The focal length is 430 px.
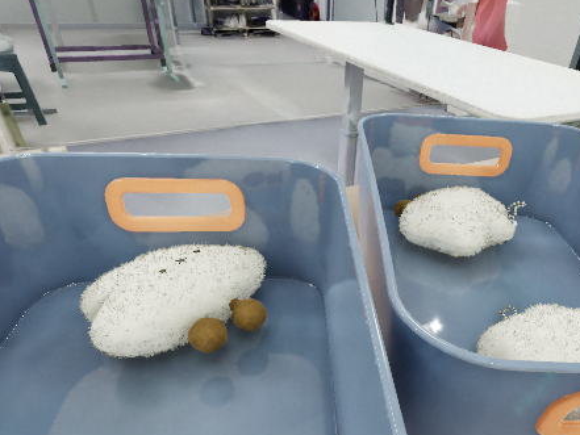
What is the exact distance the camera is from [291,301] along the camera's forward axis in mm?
284

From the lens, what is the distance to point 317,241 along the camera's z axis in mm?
282

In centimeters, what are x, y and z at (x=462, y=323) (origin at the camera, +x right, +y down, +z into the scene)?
(11.6, 7.1, 25.5)

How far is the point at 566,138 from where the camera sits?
0.348m

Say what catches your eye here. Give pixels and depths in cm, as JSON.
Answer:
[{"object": "white plush", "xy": [459, 230], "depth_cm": 30.2}]

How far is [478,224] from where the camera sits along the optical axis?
30.6 centimetres

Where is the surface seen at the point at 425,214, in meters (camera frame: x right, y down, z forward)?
(0.110, 0.001, 0.321)

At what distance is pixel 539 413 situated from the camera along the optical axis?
137 mm

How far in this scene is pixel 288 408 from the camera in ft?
0.683

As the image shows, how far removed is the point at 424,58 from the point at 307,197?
3.689 ft

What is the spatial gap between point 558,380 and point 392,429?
2.62 inches

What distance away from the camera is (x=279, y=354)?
0.242 m

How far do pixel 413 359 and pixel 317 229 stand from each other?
141 millimetres

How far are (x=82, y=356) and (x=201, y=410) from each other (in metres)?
0.080

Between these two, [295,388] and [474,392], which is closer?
[474,392]

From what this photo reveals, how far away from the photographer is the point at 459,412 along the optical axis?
0.143m
